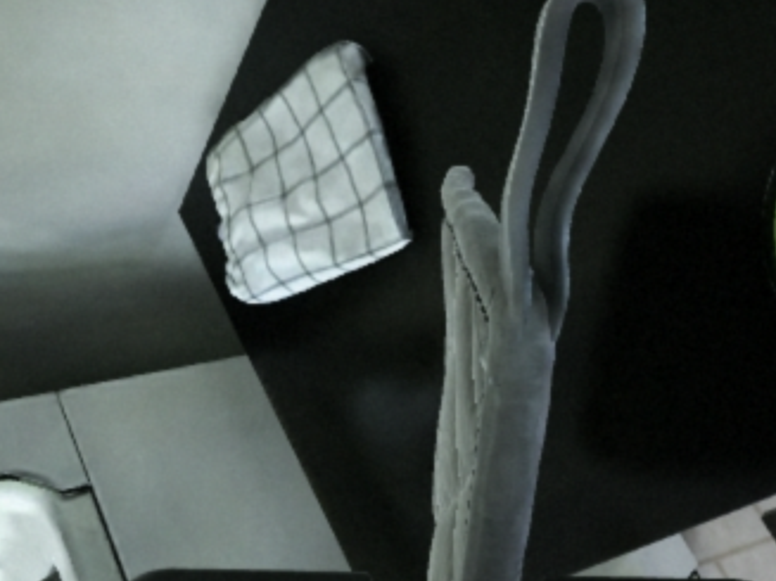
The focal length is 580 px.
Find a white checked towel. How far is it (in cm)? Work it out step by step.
Position in the image: (331, 169)
Edge pixels: (280, 88), (325, 281)
Span in pixels = sqrt((325 - 280)**2 + (281 - 88)**2) = 198 px
Real span ~ 15.0 cm
Distance = focal length * real span / span in pixels = 580 * 15.0 / 198 = 43.9 cm
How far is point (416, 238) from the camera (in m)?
0.414
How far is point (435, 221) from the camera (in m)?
0.400
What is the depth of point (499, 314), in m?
0.084
